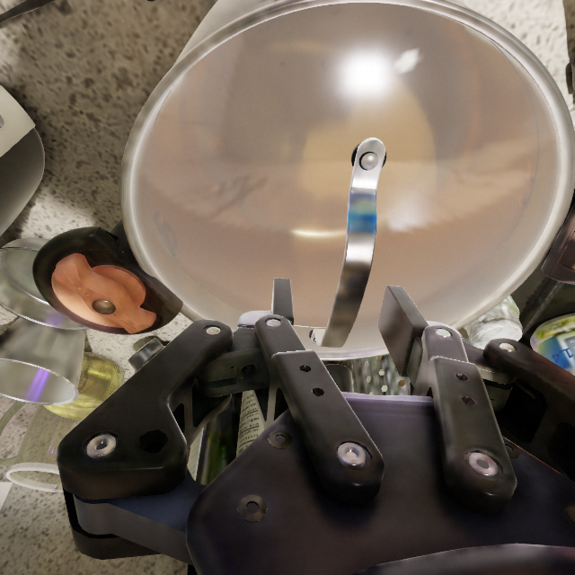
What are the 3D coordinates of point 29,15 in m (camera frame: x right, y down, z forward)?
(-0.168, -0.177, 0.257)

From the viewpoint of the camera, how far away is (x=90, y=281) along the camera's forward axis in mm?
217

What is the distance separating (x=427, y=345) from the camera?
4.73 inches

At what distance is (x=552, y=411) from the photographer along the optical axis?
0.108 meters

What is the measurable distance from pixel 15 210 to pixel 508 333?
1.333 feet

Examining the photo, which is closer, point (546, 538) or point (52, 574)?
point (546, 538)

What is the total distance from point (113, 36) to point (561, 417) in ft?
1.052

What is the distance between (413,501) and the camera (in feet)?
0.240

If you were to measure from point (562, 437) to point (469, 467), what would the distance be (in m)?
0.057

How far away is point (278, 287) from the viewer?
0.155 meters

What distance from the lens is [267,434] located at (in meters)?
0.086

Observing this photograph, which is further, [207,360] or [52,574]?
[52,574]

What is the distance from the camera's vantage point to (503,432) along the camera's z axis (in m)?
0.123

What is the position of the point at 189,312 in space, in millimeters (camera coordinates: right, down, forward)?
(-65, 16, 260)

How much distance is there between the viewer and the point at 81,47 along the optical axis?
26.9 centimetres

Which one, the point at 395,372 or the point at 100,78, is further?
the point at 395,372

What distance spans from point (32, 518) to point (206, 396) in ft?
1.733
